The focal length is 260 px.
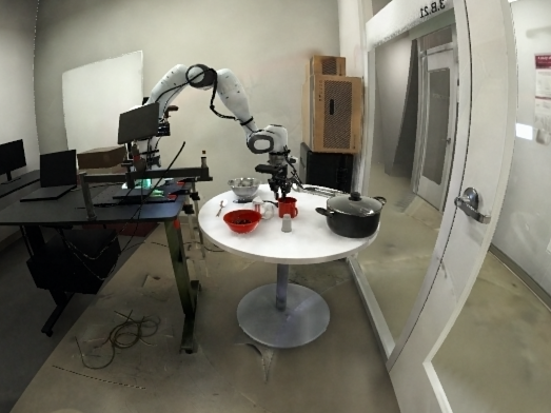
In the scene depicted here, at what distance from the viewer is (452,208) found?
2.511 ft

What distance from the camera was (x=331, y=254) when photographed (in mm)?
907

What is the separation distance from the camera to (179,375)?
106.7cm

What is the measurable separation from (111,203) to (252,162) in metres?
1.660

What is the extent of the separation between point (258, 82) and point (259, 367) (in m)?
2.271

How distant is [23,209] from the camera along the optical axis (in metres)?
0.924

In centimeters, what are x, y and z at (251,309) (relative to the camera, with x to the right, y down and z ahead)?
(-14.8, 66.3, 157.0)

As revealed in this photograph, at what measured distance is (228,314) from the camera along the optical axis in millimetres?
1539

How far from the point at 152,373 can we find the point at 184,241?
147.9 centimetres

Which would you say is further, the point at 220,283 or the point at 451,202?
the point at 220,283

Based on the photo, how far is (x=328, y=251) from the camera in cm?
92.8

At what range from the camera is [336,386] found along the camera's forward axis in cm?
105.3

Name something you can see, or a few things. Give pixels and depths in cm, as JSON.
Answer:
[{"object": "black pot", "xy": [352, 231], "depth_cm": 99.1}, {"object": "laptop computer", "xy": [59, 174], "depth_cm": 124.0}, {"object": "red bowl", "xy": [249, 213], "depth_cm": 114.1}, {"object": "brown box", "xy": [114, 159], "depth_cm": 218.7}, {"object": "glass lid", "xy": [363, 203], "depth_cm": 101.5}]

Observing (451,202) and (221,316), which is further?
(221,316)

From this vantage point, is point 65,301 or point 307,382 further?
point 65,301

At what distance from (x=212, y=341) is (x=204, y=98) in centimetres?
209.4

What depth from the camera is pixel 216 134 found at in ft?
7.913

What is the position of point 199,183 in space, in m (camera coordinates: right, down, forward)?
(-0.789, -0.235, 2.598)
